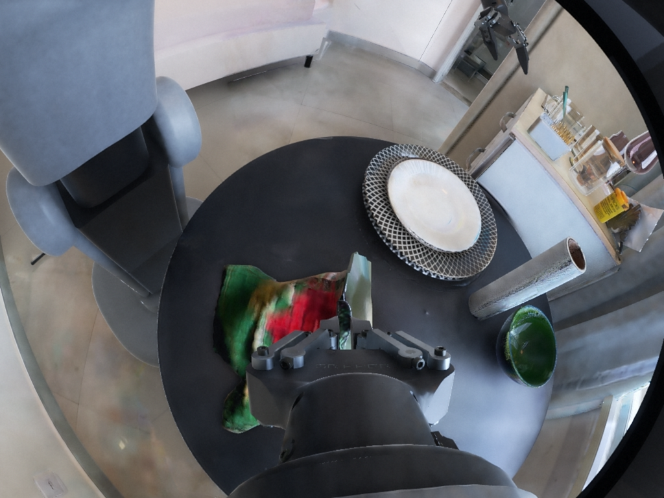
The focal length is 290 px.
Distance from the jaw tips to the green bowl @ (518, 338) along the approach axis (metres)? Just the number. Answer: 0.181
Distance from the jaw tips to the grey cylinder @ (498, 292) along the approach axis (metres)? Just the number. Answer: 0.138
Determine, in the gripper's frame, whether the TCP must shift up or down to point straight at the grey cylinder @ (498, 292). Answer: down
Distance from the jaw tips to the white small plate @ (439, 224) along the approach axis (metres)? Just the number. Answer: 0.237
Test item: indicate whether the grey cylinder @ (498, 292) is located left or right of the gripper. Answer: right
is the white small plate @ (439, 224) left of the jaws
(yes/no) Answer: no
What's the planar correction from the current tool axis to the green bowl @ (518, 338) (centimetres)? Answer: right 31.7, down 10.9
